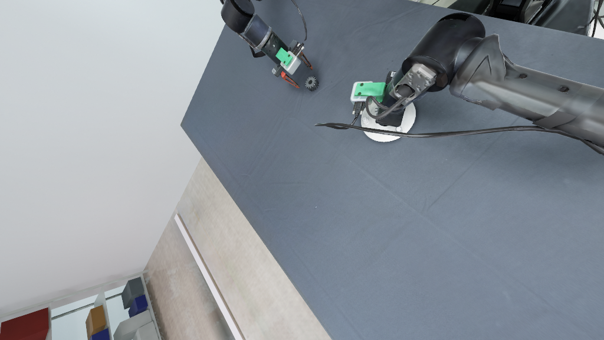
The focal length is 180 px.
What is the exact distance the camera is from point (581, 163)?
331 millimetres

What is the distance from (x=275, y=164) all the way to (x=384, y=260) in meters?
0.467

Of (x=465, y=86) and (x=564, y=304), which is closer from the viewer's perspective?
(x=465, y=86)

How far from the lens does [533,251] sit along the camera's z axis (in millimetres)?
352

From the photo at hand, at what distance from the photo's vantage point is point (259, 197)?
730 mm

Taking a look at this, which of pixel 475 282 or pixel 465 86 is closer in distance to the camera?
pixel 465 86

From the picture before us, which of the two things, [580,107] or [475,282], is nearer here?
[580,107]

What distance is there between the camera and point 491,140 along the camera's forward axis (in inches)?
15.57

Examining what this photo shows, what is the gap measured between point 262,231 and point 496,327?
64.6 cm

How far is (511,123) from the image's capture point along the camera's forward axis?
15.03 inches

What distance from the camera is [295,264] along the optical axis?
620 millimetres

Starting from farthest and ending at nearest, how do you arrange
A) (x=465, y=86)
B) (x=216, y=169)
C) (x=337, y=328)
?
(x=216, y=169), (x=337, y=328), (x=465, y=86)

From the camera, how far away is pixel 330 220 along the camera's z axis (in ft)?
1.866

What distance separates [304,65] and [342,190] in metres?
0.478

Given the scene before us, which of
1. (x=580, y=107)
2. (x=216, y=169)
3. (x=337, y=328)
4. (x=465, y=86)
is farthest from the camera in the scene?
(x=216, y=169)

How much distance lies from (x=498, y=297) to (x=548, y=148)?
310 mm

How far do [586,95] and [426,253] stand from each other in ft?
1.280

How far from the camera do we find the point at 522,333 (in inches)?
13.79

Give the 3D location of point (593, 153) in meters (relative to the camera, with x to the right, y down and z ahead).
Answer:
(0.520, -0.030, 0.325)

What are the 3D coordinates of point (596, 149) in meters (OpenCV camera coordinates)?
(0.268, -0.019, 0.166)

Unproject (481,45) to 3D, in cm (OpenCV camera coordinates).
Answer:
(18.3, -12.7, 18.6)

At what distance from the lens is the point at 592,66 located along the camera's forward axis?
0.334 m

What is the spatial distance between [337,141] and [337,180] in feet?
0.405
